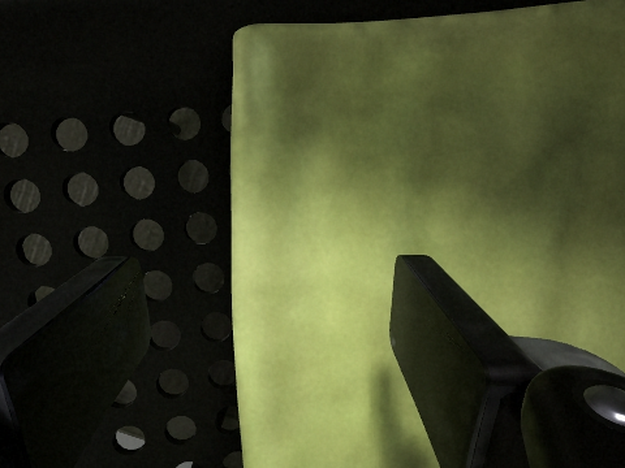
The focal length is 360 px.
Lining the jaws up with the surface at (x=376, y=354) requires a translation of 3.8 centimeters to the right and 5.3 centimeters down.
To line up with the surface at (x=503, y=147), the gripper must shift right.
In the gripper frame, the vertical correction needed to align with the surface at (x=503, y=147) is 2.6 centimeters up.
From the fingertips, the distance to the surface at (x=271, y=272) comes to 5.6 centimeters.
